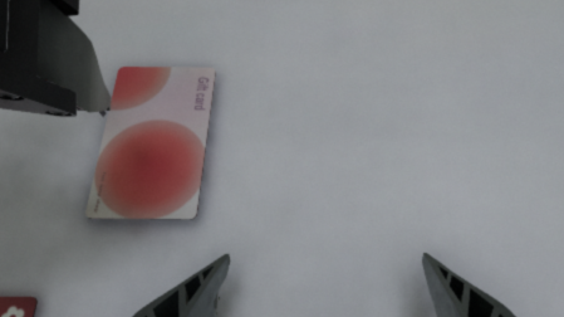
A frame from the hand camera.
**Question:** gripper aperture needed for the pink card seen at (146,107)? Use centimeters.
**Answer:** 5.5

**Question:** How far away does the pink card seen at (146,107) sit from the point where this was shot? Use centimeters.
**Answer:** 20.2

